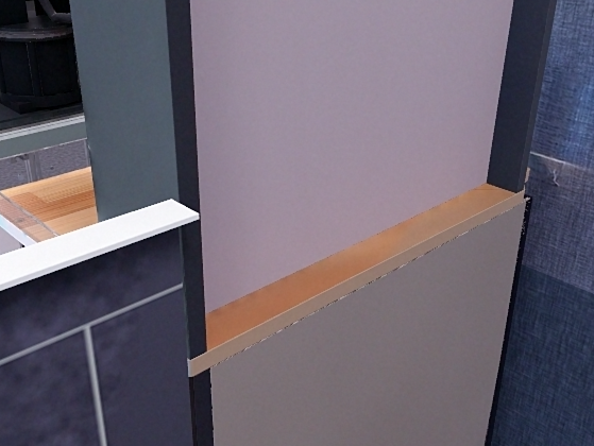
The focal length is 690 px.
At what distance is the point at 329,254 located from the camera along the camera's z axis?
1.581 feet

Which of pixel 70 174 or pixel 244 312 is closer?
pixel 244 312

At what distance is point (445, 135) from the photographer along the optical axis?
0.53 metres

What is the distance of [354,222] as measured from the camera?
489 millimetres

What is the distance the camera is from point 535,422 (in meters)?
0.75

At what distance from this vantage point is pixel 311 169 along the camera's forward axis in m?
0.44

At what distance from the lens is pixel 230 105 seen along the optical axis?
1.228 ft

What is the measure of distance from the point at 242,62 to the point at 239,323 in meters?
0.15

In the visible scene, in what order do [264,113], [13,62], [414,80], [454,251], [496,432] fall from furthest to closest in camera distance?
1. [496,432]
2. [13,62]
3. [454,251]
4. [414,80]
5. [264,113]

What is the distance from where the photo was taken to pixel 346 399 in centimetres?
50.6

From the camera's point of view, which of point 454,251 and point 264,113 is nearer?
point 264,113

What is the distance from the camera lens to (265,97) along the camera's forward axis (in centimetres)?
39.0

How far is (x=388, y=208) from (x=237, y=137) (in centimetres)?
16.7

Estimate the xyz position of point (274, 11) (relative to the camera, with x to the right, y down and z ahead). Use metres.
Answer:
(-0.012, -0.114, 0.374)

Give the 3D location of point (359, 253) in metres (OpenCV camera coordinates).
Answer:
(0.044, 0.021, 0.488)

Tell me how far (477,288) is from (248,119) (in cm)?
29.9

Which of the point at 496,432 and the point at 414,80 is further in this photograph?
the point at 496,432

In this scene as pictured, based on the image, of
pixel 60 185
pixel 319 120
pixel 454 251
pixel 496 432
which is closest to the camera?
pixel 319 120

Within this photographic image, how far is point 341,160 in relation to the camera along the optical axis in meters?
0.46

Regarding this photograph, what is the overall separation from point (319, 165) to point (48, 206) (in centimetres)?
23.7

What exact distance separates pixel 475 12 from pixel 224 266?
26.5cm

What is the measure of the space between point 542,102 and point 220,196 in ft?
1.22

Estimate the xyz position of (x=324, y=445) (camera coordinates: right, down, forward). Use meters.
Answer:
(0.020, 0.163, 0.506)
